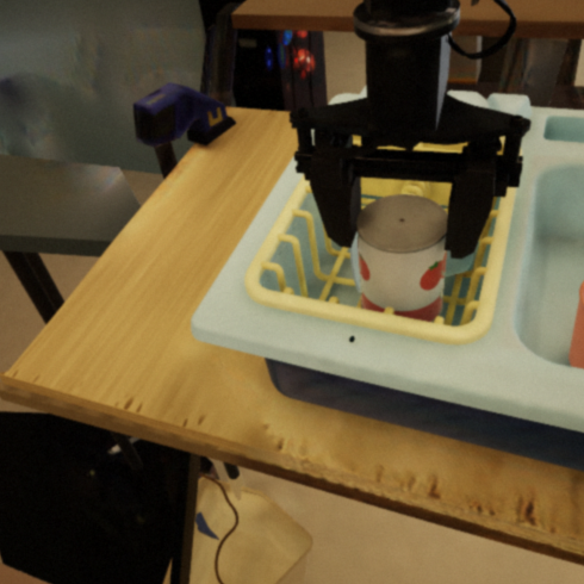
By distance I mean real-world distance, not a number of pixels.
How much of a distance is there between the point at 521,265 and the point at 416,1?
0.16 m

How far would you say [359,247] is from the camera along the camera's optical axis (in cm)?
30.4

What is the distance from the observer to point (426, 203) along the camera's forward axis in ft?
0.99

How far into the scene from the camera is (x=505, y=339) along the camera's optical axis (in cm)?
28.5

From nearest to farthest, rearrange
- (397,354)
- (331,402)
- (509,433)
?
(397,354) < (509,433) < (331,402)

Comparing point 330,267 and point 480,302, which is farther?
point 330,267

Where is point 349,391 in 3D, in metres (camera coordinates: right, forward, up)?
(0.032, 0.334, -0.056)

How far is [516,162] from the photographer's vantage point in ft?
0.83

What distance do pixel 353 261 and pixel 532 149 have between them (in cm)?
14.0

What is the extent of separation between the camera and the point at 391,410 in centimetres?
33.3

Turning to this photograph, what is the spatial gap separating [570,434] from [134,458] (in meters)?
0.86

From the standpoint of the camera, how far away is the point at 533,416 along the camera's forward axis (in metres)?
0.26

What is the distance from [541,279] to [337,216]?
0.18 metres

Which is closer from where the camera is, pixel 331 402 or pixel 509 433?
pixel 509 433

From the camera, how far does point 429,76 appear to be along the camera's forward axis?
0.23 m

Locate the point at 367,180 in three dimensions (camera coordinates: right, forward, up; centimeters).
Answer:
(5.5, 42.8, 8.0)

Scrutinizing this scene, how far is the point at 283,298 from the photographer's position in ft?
1.02
